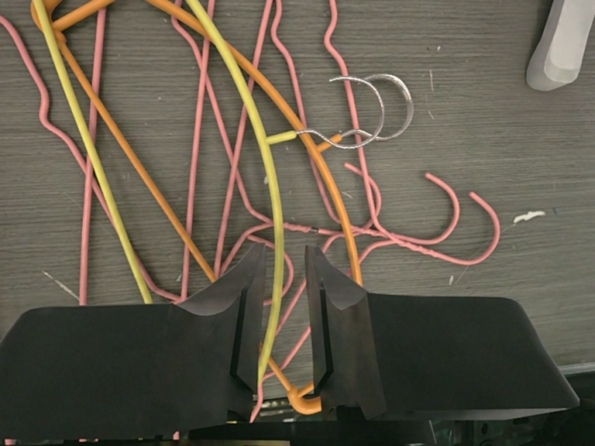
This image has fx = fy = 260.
From where this photo was taken, how far away is the spot at pixel column 543, row 189?
24 cm
Pick the farther one: the spot at pixel column 546, row 235 or the thin pink wire hanger at column 83, row 272.
the spot at pixel column 546, row 235
Q: distance between the yellow hanger at column 253, row 116 and the thin pink wire hanger at column 83, row 272?
16 cm
distance camera the yellow hanger at column 253, row 116
17 cm
In this picture, how far from the camera is the orange hanger at column 59, row 24?
17 cm
What's the z-distance of the spot at pixel column 193, row 434 from the camera?
6 cm
How far away from the viewer does the spot at pixel column 60, row 224 sit?
19 cm
